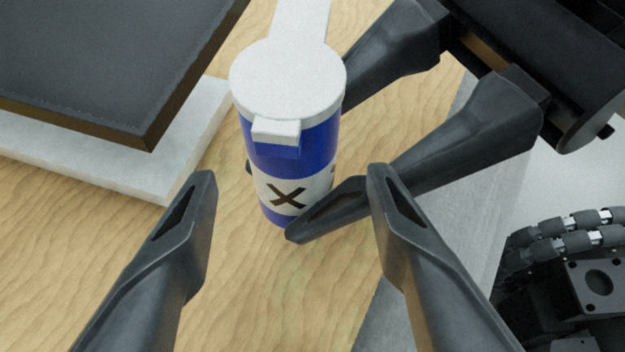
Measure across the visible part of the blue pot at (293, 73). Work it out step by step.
Physical size ≈ 5.3 cm
Edge pixels: (273, 14), (314, 203)
Size in the image = sqrt((314 - 273)^2 + (203 - 14)^2) = 193 px
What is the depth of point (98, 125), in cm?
12.5
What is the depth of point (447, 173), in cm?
11.5
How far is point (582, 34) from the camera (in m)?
0.104
